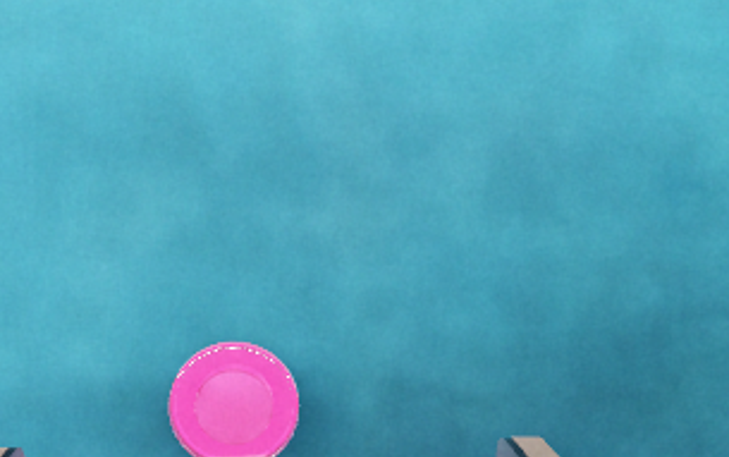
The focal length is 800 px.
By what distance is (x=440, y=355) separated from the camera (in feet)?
0.618

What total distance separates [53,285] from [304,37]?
80 mm

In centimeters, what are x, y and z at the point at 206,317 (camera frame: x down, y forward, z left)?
(2.0, 18.1, 3.6)

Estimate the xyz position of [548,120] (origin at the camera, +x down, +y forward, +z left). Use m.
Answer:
(-0.024, 0.184, -0.040)

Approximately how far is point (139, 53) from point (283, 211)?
0.047 metres

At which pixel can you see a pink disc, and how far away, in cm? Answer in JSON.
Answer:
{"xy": [223, 381], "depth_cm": 17.6}

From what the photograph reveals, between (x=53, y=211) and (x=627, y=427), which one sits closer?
(x=53, y=211)

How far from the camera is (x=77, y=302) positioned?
0.177m

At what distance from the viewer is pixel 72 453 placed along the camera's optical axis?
0.181 meters

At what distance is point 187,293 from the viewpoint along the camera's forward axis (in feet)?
0.590

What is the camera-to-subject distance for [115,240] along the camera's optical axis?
17.6 cm

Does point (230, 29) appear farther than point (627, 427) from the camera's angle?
No

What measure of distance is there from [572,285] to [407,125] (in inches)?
2.09

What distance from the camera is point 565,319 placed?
0.625 feet

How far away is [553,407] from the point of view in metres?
0.193

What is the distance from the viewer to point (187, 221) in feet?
0.583
